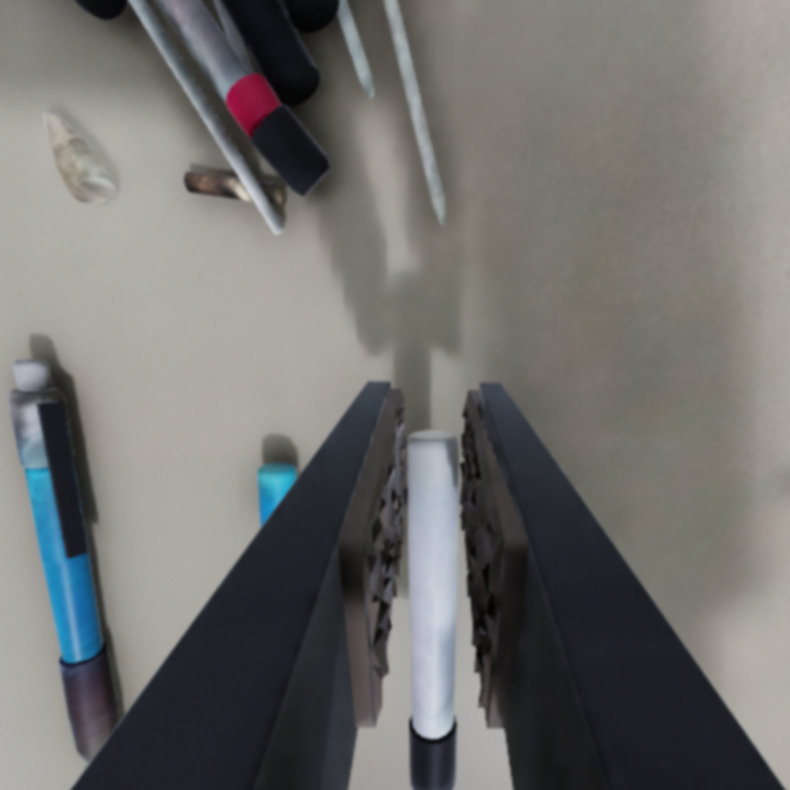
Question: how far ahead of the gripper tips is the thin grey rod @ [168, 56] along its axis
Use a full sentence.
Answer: The fingertips would draw level with the thin grey rod @ [168, 56] after a forward move of 0.039 m.

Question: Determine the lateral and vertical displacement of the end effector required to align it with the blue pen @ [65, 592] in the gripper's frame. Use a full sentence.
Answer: The sideways and vertical offset from the gripper's axis to the blue pen @ [65, 592] is 0.102 m to the left and 0.052 m down.

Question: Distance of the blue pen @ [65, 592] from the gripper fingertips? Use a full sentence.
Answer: The gap between the jaw tips and the blue pen @ [65, 592] is about 0.116 m.

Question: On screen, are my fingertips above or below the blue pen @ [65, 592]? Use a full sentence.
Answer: The fingertips appear above the blue pen @ [65, 592] in the photo.

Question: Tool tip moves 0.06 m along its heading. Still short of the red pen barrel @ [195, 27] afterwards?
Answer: No.

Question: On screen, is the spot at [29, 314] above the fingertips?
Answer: Yes.

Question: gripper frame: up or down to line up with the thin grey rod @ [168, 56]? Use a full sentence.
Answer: For pointing at the thin grey rod @ [168, 56], the required vertical shift in gripper coordinates is up.

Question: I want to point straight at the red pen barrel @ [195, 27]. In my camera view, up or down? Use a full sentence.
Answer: Going by the hand-eye camera, the hand must shift toward the red pen barrel @ [195, 27] up.

